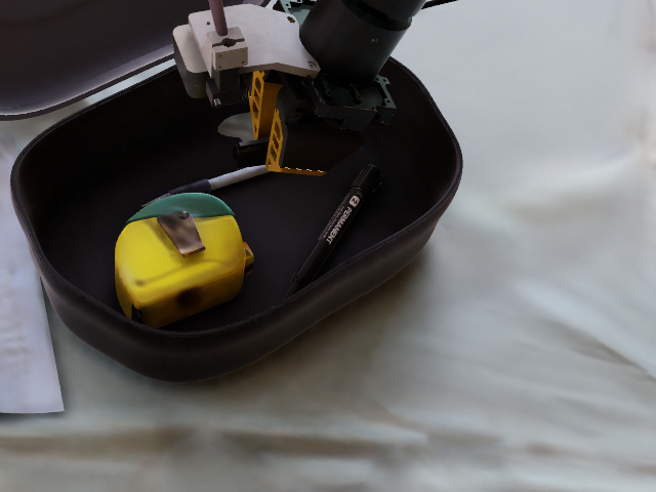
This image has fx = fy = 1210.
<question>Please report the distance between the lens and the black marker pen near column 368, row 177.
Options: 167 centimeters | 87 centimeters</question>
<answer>87 centimeters</answer>
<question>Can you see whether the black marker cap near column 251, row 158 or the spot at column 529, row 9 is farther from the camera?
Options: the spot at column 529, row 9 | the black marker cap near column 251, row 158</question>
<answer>the spot at column 529, row 9</answer>
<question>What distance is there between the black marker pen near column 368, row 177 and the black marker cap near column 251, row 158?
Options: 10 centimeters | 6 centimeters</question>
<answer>10 centimeters</answer>
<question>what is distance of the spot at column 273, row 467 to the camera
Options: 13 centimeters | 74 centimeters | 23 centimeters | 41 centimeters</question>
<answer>74 centimeters</answer>
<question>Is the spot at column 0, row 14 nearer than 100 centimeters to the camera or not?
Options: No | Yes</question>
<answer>Yes</answer>
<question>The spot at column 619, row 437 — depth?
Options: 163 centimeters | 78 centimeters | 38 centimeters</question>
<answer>78 centimeters</answer>
